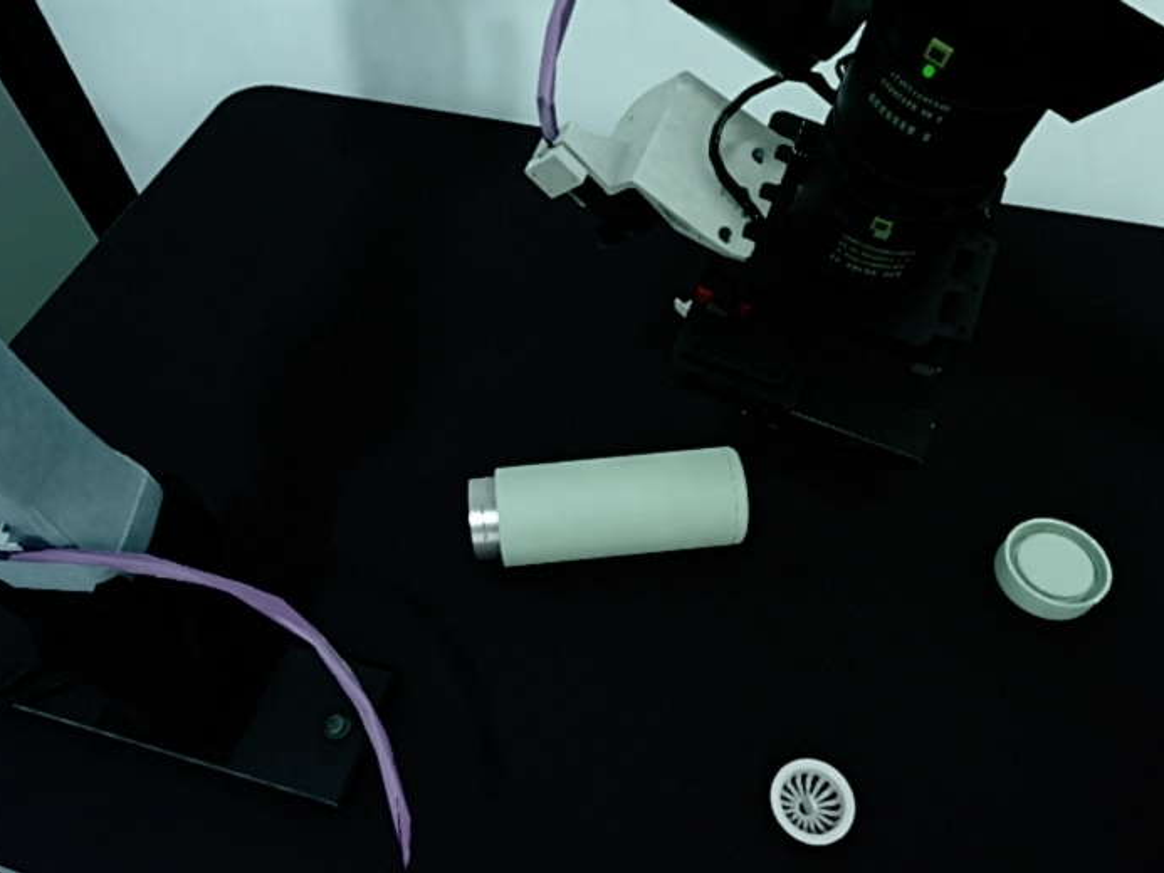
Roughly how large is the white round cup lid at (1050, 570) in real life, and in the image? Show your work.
True size ≈ 6.4 cm
Edge pixels: (1016, 605), (1087, 533)
Size in the image = √((1087 - 1016)² + (605 - 533)²) = 101 px
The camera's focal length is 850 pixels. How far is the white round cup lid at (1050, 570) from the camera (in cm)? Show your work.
Depth = focal length × true size / size in the image = 850 × 6.4 / 101 = 53.9 cm
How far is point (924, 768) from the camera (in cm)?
46.3
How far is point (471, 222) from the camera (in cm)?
72.4
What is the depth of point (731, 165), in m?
0.32
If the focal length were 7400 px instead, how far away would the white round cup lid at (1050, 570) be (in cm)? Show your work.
Depth = focal length × true size / size in the image = 7400 × 6.4 / 101 = 468.9 cm
